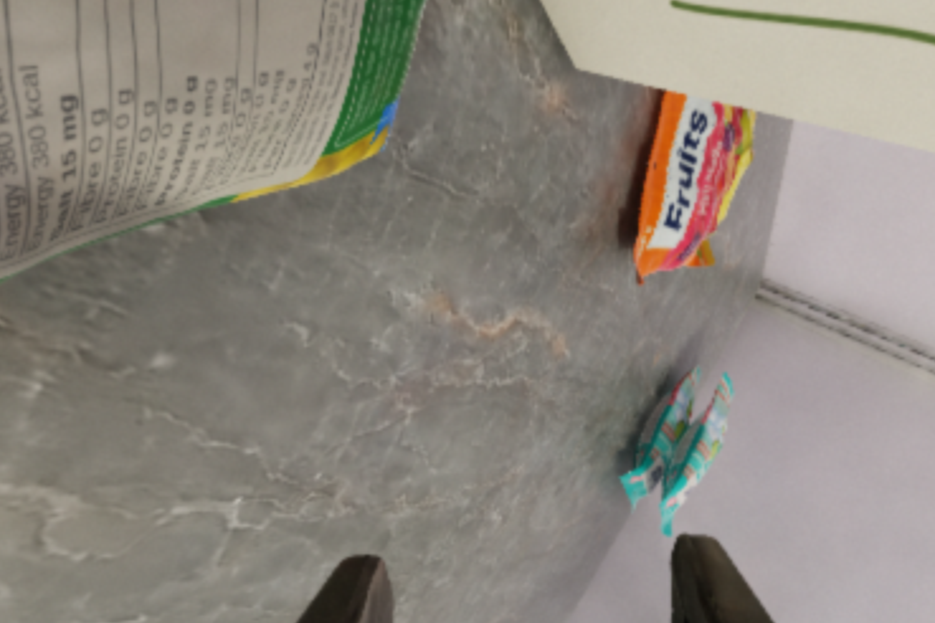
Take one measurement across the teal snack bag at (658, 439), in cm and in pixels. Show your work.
True size ≈ 15.7 cm
Edge pixels: (628, 498), (698, 364)
Size in the image = √((698 - 628)² + (498 - 364)²) = 151 px
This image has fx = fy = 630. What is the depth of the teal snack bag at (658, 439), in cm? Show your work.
Distance from the camera = focal length × true size / size in the image = 630 × 15.7 / 151 = 65.5 cm
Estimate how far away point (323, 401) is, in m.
0.225
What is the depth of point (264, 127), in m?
0.095
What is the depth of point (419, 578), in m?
0.356
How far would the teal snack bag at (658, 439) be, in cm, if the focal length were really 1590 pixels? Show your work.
Distance from the camera = focal length × true size / size in the image = 1590 × 15.7 / 151 = 165.3 cm
